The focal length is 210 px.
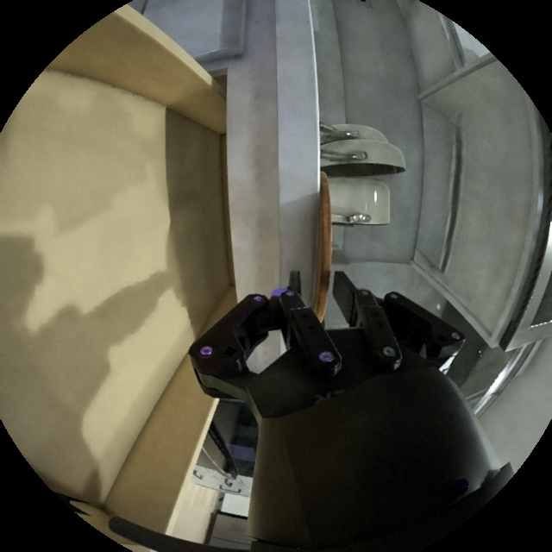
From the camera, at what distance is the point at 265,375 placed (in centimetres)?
7.5

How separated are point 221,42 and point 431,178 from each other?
84.4cm

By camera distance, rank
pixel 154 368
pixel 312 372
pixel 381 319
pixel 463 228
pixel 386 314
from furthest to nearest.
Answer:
pixel 463 228 → pixel 154 368 → pixel 386 314 → pixel 381 319 → pixel 312 372

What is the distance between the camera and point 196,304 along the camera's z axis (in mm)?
335

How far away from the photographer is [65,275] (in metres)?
0.104

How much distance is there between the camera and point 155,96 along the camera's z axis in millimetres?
150

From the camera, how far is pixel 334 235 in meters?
0.819

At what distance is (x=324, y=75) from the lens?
552 millimetres

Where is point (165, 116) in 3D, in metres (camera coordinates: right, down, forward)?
(-0.140, -0.202, 0.191)

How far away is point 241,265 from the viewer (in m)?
0.259

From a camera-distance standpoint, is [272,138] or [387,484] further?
[272,138]

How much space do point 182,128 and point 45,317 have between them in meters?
0.286

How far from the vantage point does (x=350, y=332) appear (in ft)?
0.316

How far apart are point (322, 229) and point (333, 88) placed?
811 millimetres

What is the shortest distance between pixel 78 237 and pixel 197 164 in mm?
240

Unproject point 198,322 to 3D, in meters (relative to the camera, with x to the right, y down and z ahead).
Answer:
(-0.132, 0.079, 0.343)

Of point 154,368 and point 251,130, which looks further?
point 154,368
